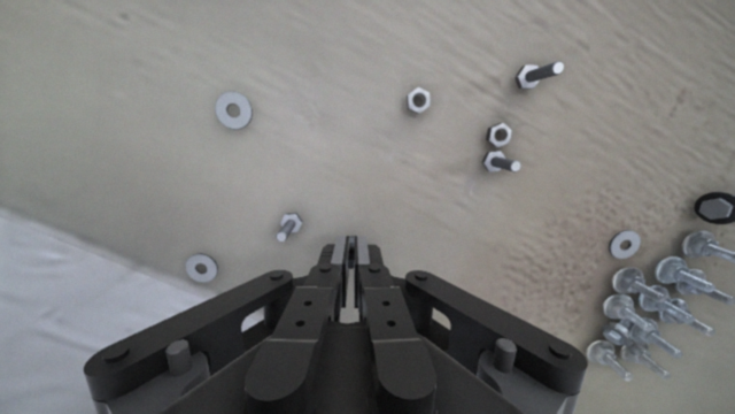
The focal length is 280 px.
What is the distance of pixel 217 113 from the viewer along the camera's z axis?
15.5 centimetres

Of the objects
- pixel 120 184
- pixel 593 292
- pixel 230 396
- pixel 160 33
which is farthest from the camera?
pixel 593 292

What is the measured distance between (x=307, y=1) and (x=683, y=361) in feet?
1.195

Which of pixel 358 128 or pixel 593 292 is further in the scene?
pixel 593 292

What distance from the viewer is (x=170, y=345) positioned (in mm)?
72

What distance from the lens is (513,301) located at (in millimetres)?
196

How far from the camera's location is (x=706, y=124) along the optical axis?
0.167m

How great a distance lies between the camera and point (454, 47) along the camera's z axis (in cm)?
15.2

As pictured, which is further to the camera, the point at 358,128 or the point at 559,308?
the point at 559,308

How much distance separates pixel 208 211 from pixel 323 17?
12.9cm

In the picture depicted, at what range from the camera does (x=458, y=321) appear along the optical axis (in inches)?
3.54

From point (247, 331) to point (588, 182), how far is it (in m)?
0.207

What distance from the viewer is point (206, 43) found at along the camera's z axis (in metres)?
0.148

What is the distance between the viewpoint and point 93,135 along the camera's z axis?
6.22 inches

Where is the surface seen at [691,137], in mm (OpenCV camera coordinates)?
(197, -42, 169)

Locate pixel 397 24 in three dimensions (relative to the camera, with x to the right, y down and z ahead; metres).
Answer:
(0.016, -0.097, 0.148)

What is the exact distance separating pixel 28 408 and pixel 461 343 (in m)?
0.160
